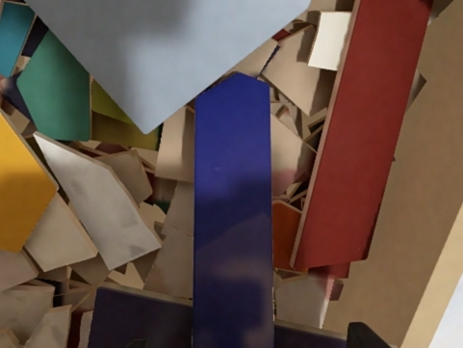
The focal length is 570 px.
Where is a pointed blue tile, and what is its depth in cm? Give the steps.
Location: (218, 338)
Edge pixels: (193, 262), (273, 263)
Size in pixels = sqrt((273 - 193)^2 + (263 - 262)^2) = 80 px
Real size ≈ 2.2 cm
Distance from the camera = focal length * real size / size in pixels = 570 * 2.2 / 80 = 15.7 cm
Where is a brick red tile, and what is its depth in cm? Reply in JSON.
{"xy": [369, 76], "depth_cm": 17.7}
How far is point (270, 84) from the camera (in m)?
0.217
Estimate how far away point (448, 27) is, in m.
0.184
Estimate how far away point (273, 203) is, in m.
0.200
